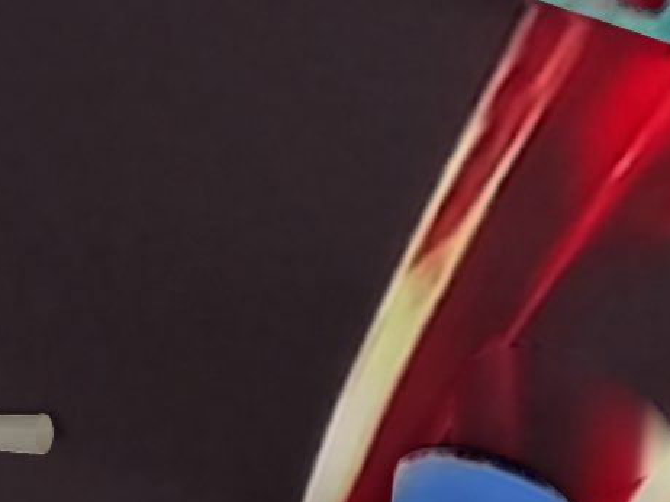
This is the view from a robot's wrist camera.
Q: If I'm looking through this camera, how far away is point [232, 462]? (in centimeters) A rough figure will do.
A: ~11 cm.
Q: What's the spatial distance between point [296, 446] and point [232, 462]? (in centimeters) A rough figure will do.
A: ~1 cm.
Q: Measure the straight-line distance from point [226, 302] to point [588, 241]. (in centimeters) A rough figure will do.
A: ~4 cm.
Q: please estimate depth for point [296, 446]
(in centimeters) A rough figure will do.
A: ~11 cm.
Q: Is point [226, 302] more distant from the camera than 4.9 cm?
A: Yes.
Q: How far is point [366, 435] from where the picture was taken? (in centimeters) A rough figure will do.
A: ~11 cm.
